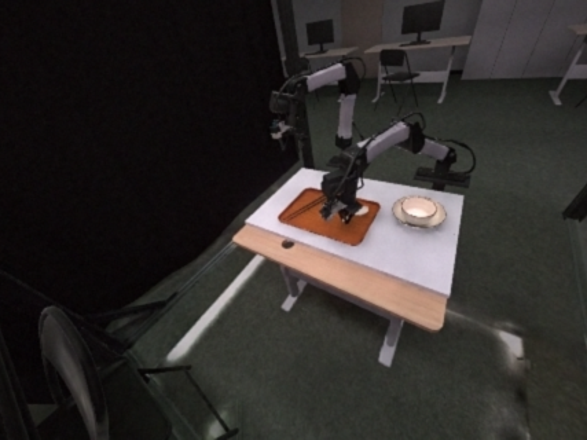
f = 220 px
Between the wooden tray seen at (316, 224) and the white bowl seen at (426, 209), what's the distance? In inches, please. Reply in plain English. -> Measured in 3D, the distance from the wooden tray seen at (316, 224) to the white bowl seen at (426, 209) is 16.5 in.
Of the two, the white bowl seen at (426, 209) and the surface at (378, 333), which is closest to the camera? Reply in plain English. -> Between the white bowl seen at (426, 209) and the surface at (378, 333), the one that comes first in depth is the white bowl seen at (426, 209).
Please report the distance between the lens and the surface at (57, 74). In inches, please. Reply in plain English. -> From the lens, the surface at (57, 74) is about 40.1 in away.
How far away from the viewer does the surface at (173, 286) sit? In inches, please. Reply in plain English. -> The camera's distance to the surface at (173, 286) comes out to 64.2 in.
